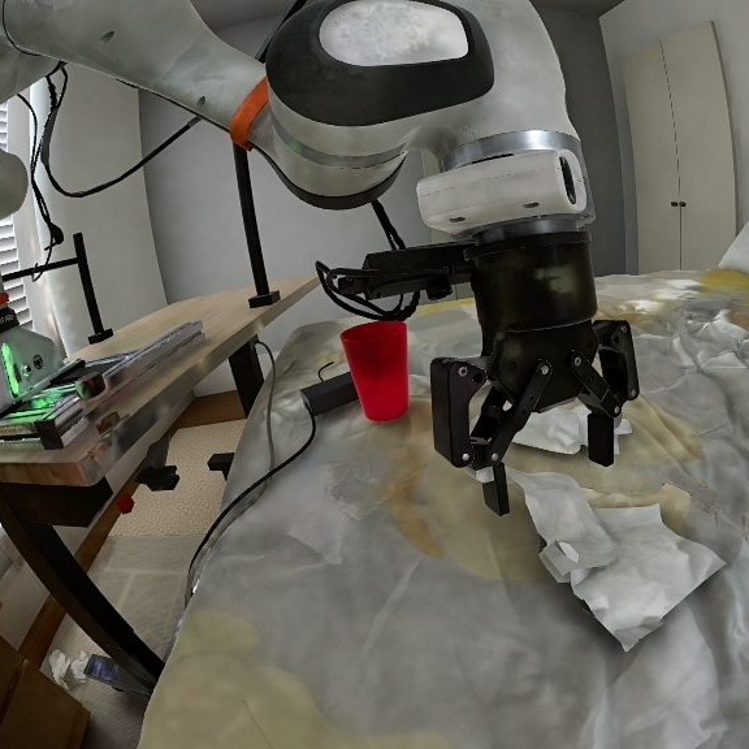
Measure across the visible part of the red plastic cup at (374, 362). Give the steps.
Physical size ≈ 12.3 cm
Opposite edges: (373, 321), (376, 421)
Size in pixels = √((376 - 373)² + (421 - 321)²) = 100 px
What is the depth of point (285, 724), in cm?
15.1
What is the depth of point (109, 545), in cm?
113.2
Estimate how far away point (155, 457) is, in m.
0.431
